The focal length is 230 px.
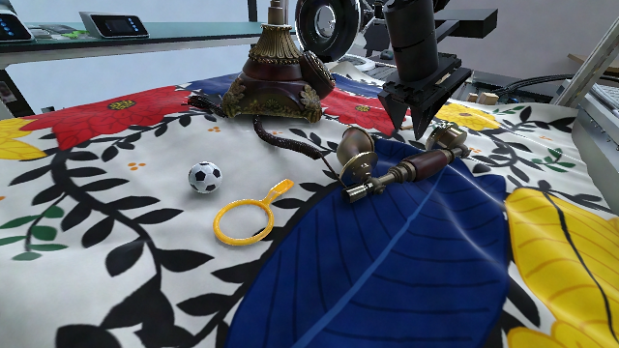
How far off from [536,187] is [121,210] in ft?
1.736

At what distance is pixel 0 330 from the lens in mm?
123

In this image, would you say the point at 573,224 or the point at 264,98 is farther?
the point at 264,98

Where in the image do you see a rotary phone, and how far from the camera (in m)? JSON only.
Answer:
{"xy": [255, 92], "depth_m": 0.404}

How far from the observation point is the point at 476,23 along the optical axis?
12.29 inches

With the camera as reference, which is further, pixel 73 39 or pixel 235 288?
pixel 73 39

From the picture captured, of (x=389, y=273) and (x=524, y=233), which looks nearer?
(x=389, y=273)

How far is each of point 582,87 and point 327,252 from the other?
0.663m

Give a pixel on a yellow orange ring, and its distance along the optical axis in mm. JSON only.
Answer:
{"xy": [281, 186], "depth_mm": 282}

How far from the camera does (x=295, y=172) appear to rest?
30.8 centimetres

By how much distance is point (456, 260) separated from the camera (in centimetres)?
20.8

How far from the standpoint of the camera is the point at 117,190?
256 millimetres

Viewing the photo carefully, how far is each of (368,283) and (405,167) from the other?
15.1 cm

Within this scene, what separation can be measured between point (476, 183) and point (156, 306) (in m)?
0.393

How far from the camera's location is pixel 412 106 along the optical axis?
34.2cm

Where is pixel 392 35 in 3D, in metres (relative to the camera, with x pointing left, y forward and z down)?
(-0.112, 0.310, -0.188)

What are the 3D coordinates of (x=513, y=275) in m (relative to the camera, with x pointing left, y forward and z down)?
(-0.187, 0.210, 0.093)

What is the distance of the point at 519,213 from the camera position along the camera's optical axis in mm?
281

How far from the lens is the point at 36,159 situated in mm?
291
